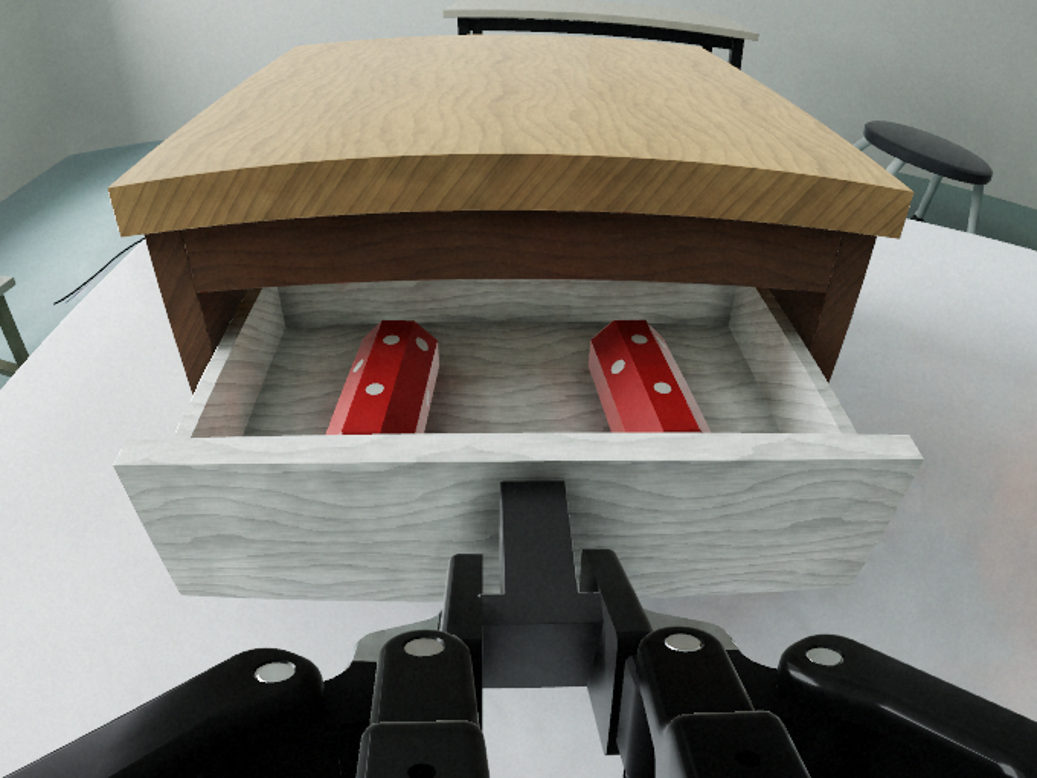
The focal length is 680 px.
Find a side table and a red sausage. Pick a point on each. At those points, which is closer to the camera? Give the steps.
Side table: pixel (633, 22), depth ≈ 143.9 cm
Red sausage: pixel (642, 369), depth ≈ 17.0 cm
Depths: 17.0 < 143.9
Closer to the camera: red sausage
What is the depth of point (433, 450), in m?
0.124
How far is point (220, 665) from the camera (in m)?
0.079
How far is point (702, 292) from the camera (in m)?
0.218
